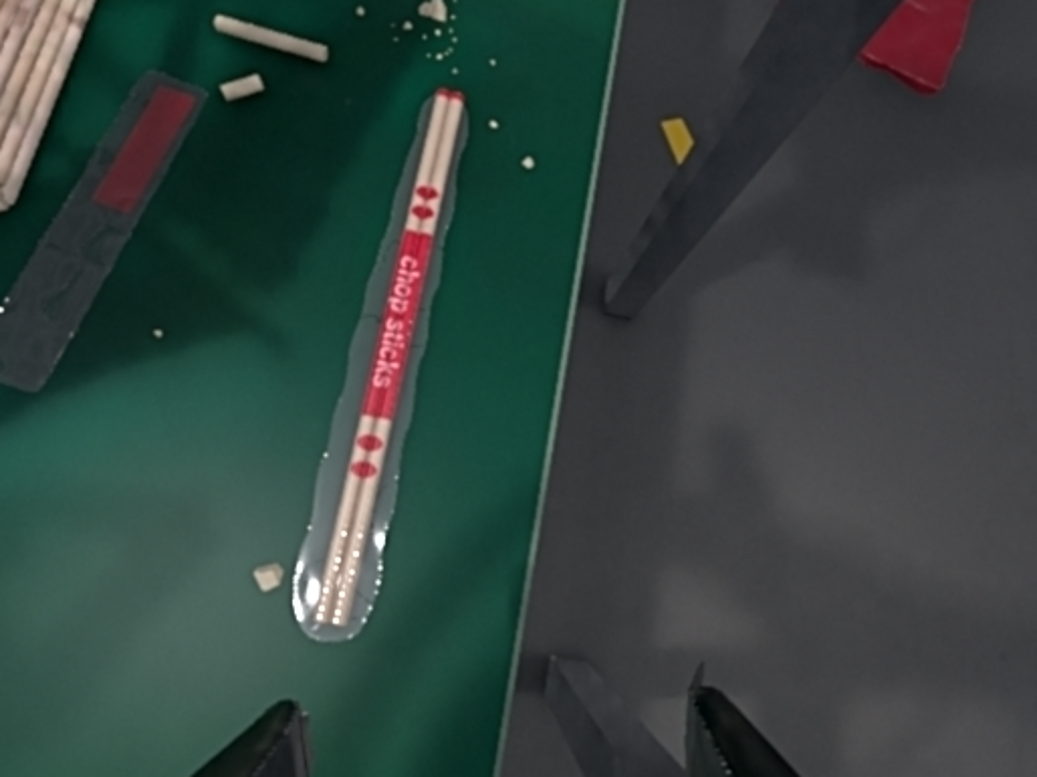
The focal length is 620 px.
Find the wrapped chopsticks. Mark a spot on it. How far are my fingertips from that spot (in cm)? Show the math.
Where the fingertips would meet: pixel (498, 728), depth ≈ 8.4 cm
Wrapped chopsticks: pixel (386, 400), depth ≈ 18.7 cm
Ahead = object depth - fingertip depth = 18.7 - 8.4 = 10.3 cm
Right of the fingertips ≈ -4.1 cm
Down from the fingertips ≈ -4.2 cm
Total distance = sqrt(ahead^2 + right^2 + down^2) = sqrt(10.3^2 + (-4.1)^2 + (-4.2)^2) = 11.9 cm
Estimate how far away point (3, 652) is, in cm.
16.4
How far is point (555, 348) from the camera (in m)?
0.203
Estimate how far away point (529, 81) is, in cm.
22.4
